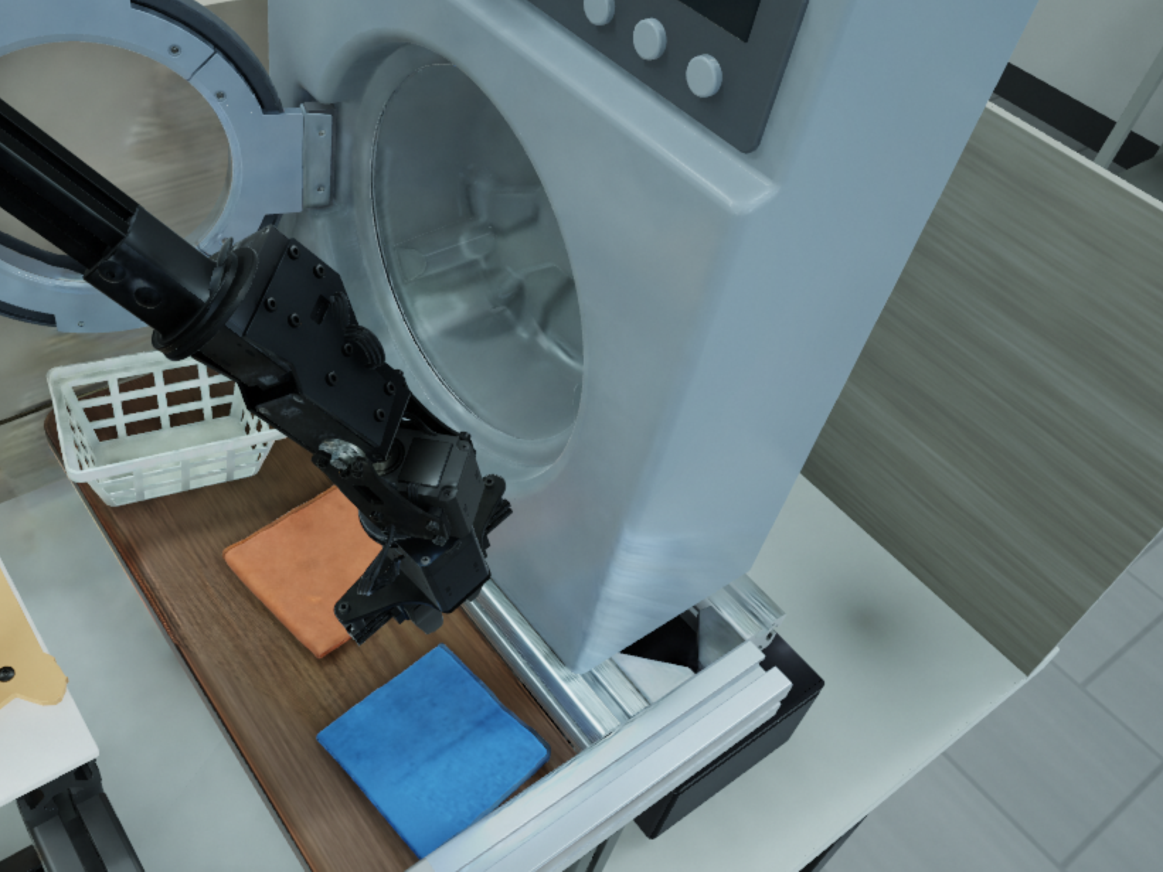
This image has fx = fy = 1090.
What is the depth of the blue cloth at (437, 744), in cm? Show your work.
Actual span ≈ 10.2 cm
Edges: (371, 801), (495, 695)
Apparent span = √((495 - 371)² + (801 - 695)²) = 163 px
Distance = focal length × actual span / apparent span = 1090 × 10.2 / 163 = 68.2 cm
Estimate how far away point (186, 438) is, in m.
0.801
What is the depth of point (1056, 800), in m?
1.660
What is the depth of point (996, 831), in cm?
161.2
